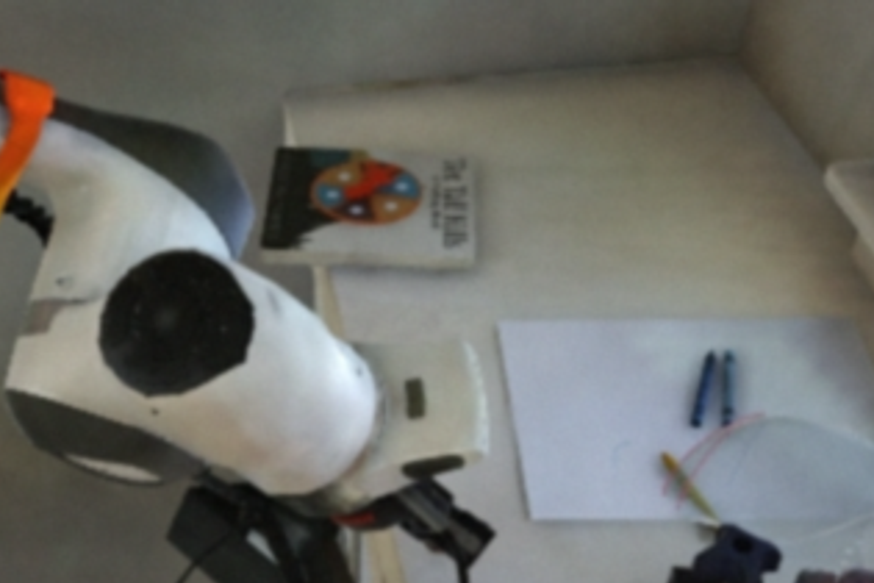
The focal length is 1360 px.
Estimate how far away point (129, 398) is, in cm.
60.0
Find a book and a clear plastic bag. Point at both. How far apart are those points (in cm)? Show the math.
Book: pixel (289, 192), depth ≈ 120.6 cm
Clear plastic bag: pixel (744, 478), depth ≈ 88.4 cm
Offset across the image ≈ 37.8 cm
Depth offset = 120.6 - 88.4 = 32.2 cm
Total distance = √(offset across the image² + depth offset²) = √(37.8² + 32.2²) = 49.7 cm
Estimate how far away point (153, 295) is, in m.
0.599
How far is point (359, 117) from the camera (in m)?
1.323
